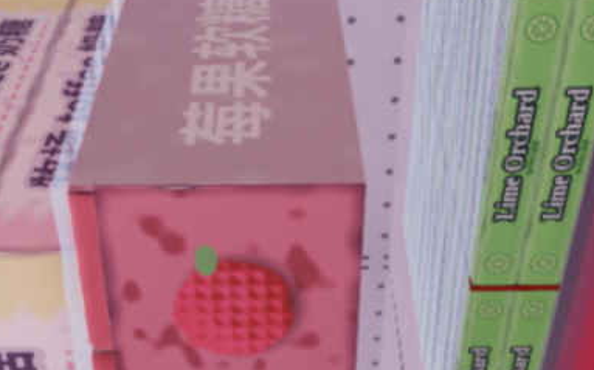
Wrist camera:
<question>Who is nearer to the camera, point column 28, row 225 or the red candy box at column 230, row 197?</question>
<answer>The red candy box at column 230, row 197.</answer>
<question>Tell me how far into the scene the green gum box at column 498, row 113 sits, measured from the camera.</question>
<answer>200 mm.</answer>
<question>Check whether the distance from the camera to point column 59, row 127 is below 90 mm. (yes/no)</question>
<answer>No.</answer>
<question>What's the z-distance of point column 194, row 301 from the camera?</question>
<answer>137 mm.</answer>
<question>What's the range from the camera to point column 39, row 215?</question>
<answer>165 mm.</answer>
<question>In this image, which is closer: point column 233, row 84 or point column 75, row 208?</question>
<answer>Point column 75, row 208.</answer>
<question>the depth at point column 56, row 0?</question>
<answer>246 mm.</answer>
